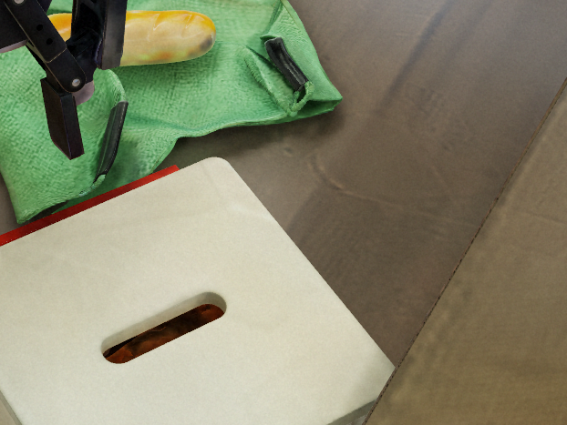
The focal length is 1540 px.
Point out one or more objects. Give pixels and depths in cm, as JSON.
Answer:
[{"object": "bread roll", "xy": [187, 39], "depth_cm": 88.0}]

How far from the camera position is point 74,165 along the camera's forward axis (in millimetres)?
841

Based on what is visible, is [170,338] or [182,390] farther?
[170,338]

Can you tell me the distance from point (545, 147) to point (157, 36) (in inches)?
10.23

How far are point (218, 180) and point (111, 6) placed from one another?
0.093 metres

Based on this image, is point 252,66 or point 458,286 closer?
point 458,286

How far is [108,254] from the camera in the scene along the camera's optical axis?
68.0cm

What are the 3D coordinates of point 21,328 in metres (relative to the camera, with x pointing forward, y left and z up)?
(0.652, 0.111, -0.049)

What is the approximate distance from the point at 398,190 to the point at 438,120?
6.1cm

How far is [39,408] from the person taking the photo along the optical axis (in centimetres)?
62.8

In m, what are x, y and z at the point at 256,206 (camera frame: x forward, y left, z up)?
(0.704, 0.012, 0.003)

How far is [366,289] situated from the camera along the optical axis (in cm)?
81.7

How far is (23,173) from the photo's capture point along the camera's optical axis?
2.748ft

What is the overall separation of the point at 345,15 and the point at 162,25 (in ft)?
0.424

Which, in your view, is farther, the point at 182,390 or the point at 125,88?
the point at 125,88

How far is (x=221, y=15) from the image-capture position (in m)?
0.935

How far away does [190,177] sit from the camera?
0.712 m

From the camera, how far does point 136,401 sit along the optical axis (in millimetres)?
633
